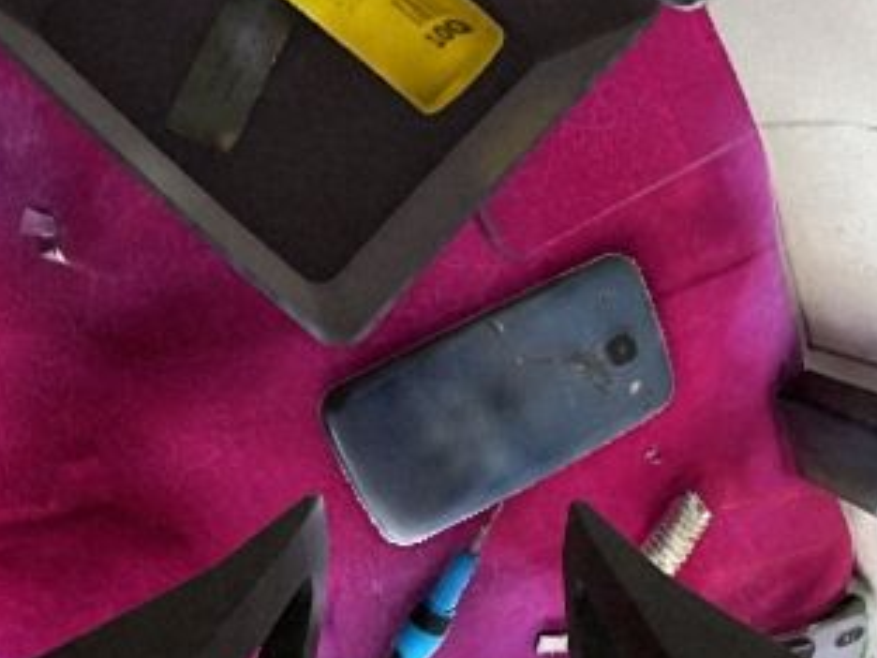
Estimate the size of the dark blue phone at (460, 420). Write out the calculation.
True size ≈ 12.3 cm
Edges: (347, 477), (657, 322)
Apparent size = sqrt((657 - 347)^2 + (477 - 322)^2) = 347 px
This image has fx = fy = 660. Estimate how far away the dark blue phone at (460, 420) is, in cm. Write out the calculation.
Distance = focal length * true size / apparent size = 660 * 12.3 / 347 = 23.4 cm
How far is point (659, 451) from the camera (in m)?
0.26
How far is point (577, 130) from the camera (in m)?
0.22
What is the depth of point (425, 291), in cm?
21.9
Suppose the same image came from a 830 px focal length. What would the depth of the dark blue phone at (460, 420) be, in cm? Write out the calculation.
Distance = focal length * true size / apparent size = 830 * 12.3 / 347 = 29.4 cm
